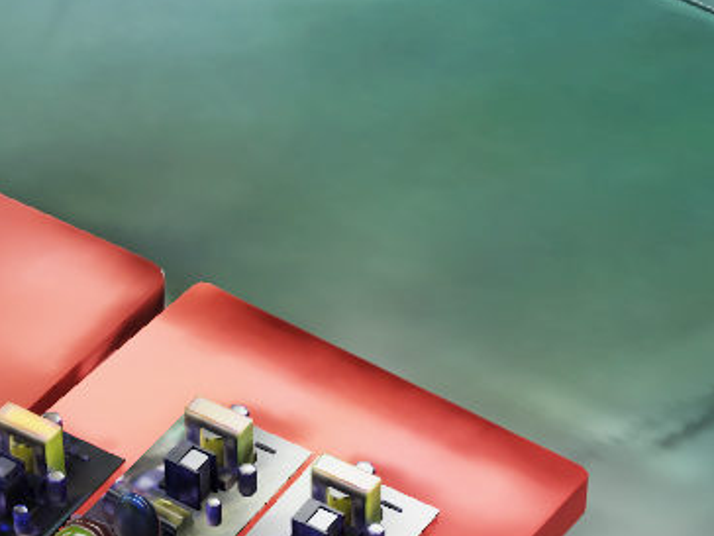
Point column 177, row 238 sits 1.4 m from the camera.
Between point column 673, row 124 and point column 51, row 438, the greater distance from the camera belongs to point column 673, row 124.
The photo places point column 67, row 136 at a depth of 1.5 m.
